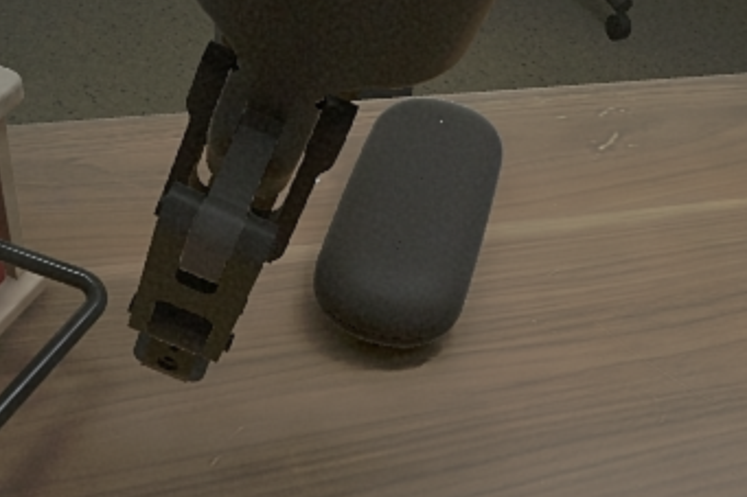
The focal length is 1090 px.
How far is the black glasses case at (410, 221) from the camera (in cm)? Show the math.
Actual span ≈ 6.8 cm
Edges: (342, 198), (481, 245)
Span in pixels = √((481 − 342)² + (245 − 198)²) = 147 px
Distance from the camera = focal length × actual span / span in pixels = 1090 × 6.8 / 147 = 50.4 cm
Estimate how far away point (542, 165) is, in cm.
59.2
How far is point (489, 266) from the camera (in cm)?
53.4
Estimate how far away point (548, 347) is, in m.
0.503
